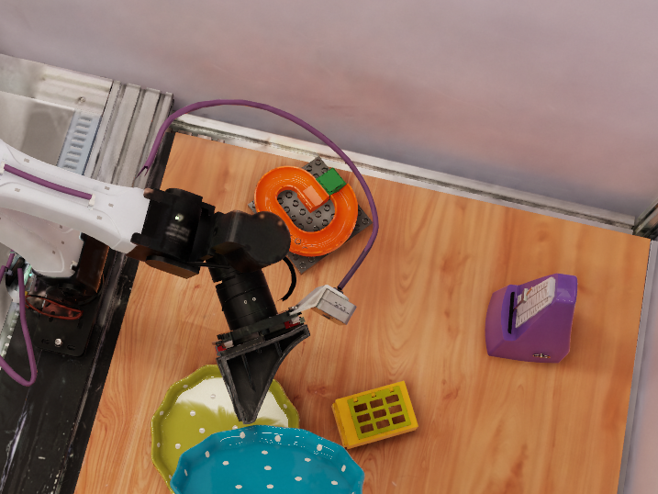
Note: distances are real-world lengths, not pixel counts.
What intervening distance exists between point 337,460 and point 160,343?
400 millimetres

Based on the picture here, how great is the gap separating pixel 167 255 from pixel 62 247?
206 millimetres

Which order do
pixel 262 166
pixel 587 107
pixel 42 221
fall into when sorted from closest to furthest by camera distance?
1. pixel 42 221
2. pixel 587 107
3. pixel 262 166

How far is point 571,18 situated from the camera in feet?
3.781

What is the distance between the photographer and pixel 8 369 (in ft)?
4.125

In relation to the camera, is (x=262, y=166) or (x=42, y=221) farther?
(x=262, y=166)

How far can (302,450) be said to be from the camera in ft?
3.763

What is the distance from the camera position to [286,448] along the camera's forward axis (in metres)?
1.148

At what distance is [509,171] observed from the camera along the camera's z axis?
1544mm

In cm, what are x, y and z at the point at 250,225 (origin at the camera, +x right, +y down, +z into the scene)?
(-8.2, -2.2, 108.8)

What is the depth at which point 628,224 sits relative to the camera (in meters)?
1.573

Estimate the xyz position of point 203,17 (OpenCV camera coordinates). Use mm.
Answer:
(-158, -288, 1329)

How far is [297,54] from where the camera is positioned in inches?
53.62

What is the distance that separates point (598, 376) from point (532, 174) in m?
0.307

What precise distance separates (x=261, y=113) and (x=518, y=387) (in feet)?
1.776

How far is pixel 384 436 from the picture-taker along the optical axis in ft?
4.530

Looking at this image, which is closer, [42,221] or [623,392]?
[42,221]
